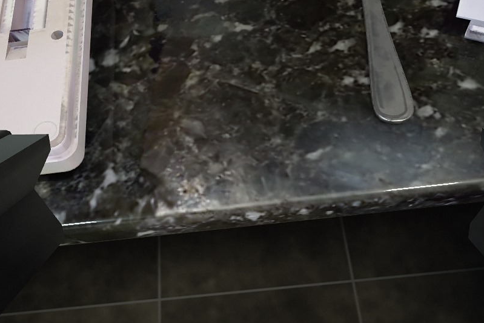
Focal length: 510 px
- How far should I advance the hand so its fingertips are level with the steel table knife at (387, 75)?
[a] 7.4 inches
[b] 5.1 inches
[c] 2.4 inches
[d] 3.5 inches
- a
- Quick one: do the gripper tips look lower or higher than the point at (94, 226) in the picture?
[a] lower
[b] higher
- b
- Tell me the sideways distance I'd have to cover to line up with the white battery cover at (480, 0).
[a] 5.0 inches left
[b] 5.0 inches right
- b
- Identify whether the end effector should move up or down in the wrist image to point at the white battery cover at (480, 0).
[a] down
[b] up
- b
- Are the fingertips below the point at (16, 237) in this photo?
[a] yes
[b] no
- b
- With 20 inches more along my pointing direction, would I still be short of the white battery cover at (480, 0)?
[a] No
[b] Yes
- a
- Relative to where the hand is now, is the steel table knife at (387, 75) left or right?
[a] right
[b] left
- a
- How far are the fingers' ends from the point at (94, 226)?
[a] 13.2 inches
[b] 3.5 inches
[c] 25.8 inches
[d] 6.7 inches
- d
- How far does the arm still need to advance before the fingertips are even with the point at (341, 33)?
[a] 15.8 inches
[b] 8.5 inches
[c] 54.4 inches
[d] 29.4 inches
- b
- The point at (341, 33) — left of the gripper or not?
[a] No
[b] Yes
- a
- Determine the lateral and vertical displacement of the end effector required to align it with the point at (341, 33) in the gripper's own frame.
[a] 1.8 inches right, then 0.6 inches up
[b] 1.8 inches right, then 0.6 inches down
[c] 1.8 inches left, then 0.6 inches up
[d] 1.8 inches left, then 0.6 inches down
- a
